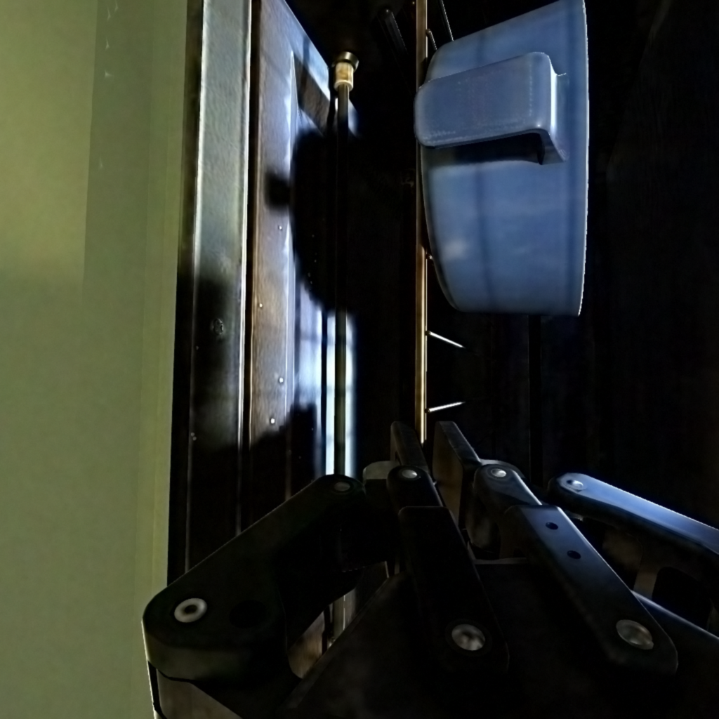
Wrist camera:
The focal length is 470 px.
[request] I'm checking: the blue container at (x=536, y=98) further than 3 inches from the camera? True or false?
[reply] True.
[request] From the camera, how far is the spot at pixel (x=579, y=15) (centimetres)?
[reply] Approx. 13.1 centimetres.
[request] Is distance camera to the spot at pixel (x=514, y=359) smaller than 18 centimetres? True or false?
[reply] False.
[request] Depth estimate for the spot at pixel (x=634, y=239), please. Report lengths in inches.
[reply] Approx. 11.1 inches.
